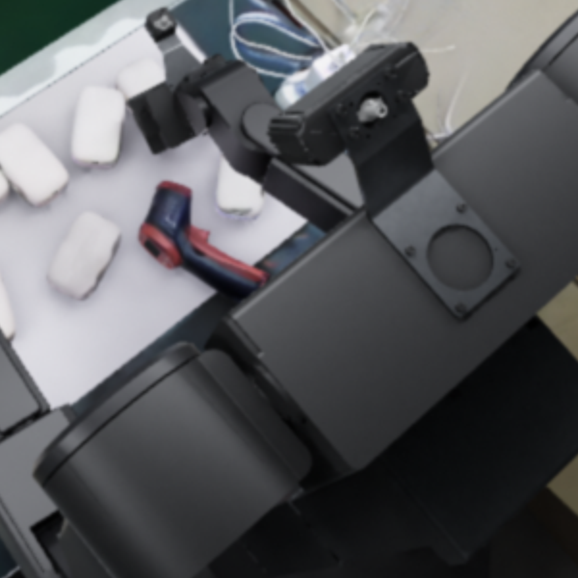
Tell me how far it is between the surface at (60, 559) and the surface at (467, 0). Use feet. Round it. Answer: 3 ft.
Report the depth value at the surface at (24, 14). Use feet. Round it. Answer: 4 ft.
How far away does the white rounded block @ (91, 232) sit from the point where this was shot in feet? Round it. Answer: 4 ft.
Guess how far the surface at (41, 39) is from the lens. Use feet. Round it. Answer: 4 ft.
